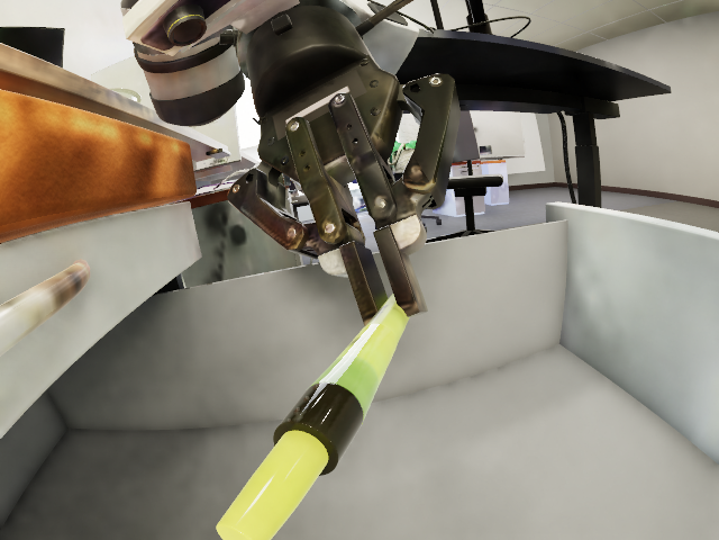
[request] Determine whether pixel (425, 461) is positioned farther from the camera than pixel (144, 266). Reply YES or NO.
[reply] YES
[request] Find the depth of pixel (263, 186). No need to be exact.
[reply] 0.16 m
[request] Judging by depth only, is pixel (306, 360) nearer to the viewer than the yellow highlighter pen near (390, 316)? Reply YES or NO.
[reply] NO
[request] The yellow highlighter pen near (390, 316) from pixel (306, 360), distance? No need to be exact.
[reply] 0.12 m
